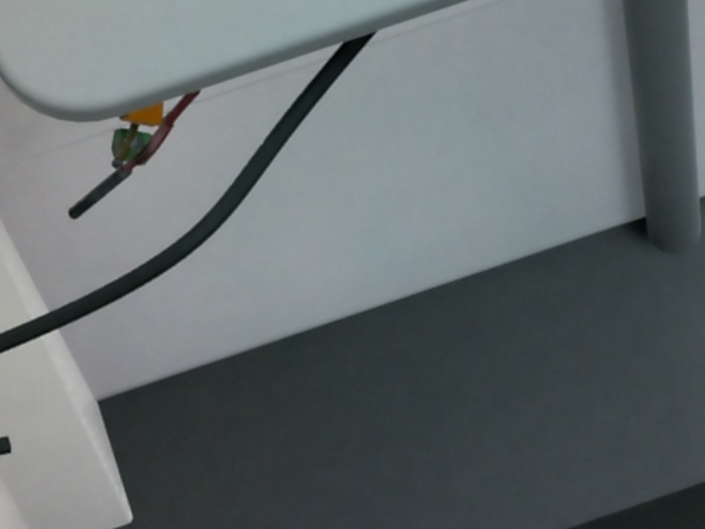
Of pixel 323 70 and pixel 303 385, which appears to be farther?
pixel 303 385

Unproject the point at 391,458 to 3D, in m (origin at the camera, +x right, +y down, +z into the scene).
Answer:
(0.019, 0.092, 1.540)

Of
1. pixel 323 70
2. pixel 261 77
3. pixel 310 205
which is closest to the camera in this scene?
pixel 323 70

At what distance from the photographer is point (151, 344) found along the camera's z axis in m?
1.50

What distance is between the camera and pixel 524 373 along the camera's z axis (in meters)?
1.55

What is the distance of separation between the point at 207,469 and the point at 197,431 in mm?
19

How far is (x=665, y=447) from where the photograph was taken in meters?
1.53

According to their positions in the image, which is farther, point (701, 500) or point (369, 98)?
point (701, 500)

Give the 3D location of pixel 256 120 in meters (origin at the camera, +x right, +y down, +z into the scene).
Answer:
(-0.038, -0.057, 1.289)

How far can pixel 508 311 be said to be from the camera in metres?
1.56

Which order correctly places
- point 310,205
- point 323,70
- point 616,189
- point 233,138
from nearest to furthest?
1. point 323,70
2. point 233,138
3. point 310,205
4. point 616,189

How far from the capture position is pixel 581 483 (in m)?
1.53

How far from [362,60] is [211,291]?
0.722 ft

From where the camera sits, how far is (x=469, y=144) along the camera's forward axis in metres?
1.39

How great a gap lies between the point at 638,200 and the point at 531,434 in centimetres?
12.3

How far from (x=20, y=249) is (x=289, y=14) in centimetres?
42.0

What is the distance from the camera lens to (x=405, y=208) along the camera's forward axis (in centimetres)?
143.8

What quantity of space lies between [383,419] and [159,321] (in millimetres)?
135

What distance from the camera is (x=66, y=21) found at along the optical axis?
0.94 meters

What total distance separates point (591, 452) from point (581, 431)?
0.01 meters

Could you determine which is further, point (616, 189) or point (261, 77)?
point (616, 189)

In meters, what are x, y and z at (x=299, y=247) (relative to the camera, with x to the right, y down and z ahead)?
(-0.024, -0.007, 1.441)

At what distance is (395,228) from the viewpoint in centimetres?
145.8
